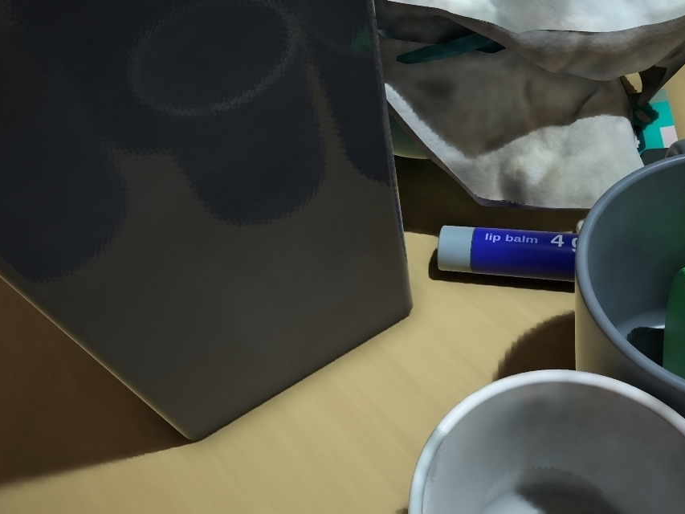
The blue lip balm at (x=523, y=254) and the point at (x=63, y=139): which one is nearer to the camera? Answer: the point at (x=63, y=139)
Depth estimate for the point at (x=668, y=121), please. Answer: 33.3 cm
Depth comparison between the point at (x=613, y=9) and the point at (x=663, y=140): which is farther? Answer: the point at (x=663, y=140)
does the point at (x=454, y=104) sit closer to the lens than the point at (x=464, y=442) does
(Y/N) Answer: N
